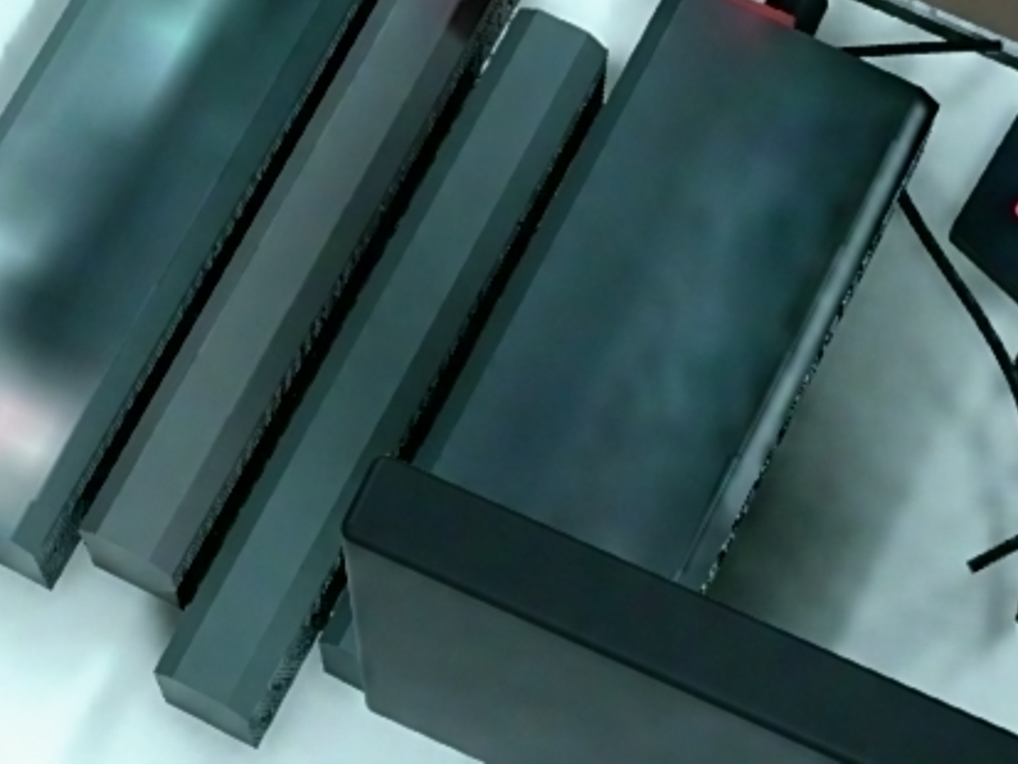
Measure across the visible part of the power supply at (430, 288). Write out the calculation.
True size ≈ 27.6 cm
Edge pixels: (200, 719), (572, 25)
Size in pixels = √((572 − 200)² + (719 − 25)²) = 787 px
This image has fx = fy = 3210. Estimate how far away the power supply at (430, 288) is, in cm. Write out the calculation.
Depth = focal length × true size ÷ size in pixels = 3210 × 27.6 ÷ 787 = 112.6 cm
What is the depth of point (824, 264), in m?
1.105
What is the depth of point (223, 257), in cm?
114.3
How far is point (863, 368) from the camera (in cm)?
115.3
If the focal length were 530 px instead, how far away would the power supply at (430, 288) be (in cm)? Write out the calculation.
Depth = focal length × true size ÷ size in pixels = 530 × 27.6 ÷ 787 = 18.6 cm
